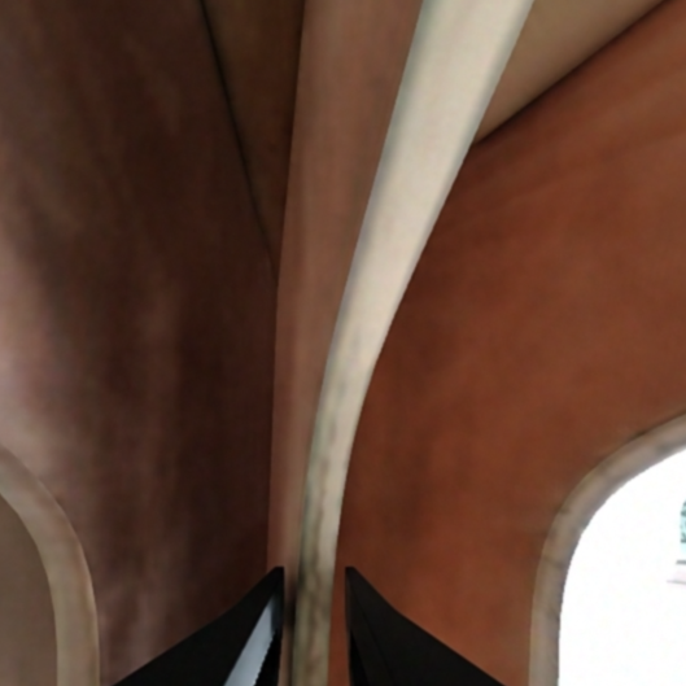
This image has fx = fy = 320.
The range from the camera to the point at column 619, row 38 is 18.6 cm.
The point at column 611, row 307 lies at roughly 15.4 cm from the camera.
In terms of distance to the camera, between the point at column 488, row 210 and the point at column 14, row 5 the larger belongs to the point at column 488, row 210.
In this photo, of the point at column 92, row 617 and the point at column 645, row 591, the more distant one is the point at column 645, row 591.
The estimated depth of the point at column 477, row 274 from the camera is 20.5 cm.
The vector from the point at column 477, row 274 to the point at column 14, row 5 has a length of 21.1 cm.
